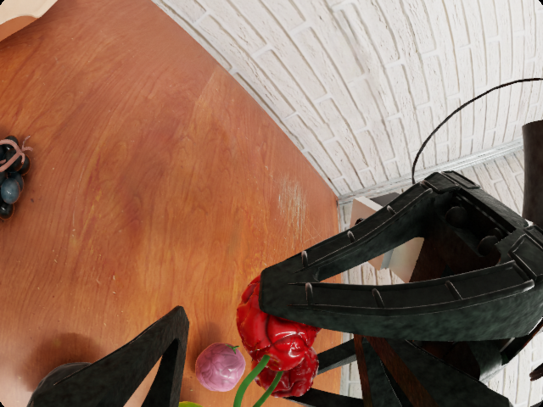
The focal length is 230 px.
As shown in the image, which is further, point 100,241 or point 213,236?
point 213,236

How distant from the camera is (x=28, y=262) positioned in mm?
110

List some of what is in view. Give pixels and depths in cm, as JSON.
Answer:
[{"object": "pink round produce", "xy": [209, 369], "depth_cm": 18.5}]

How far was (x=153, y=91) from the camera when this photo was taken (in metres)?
0.267

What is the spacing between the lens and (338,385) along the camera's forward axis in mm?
481

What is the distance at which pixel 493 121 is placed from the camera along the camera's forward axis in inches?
16.86

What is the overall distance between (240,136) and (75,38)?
327mm

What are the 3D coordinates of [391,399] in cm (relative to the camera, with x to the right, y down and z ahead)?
(4.8, 7.9, 6.0)

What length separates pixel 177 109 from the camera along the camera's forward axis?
29.9 centimetres

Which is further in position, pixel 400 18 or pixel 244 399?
pixel 400 18

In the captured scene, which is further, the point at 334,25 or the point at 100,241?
the point at 334,25

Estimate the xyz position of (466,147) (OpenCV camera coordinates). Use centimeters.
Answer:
(62.2, -18.0, 54.1)

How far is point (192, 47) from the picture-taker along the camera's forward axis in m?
0.356

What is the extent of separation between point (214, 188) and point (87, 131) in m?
0.190

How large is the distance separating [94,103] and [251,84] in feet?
1.152

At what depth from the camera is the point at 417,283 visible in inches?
1.66

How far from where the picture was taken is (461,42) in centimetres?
28.9

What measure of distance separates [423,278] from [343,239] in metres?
0.061
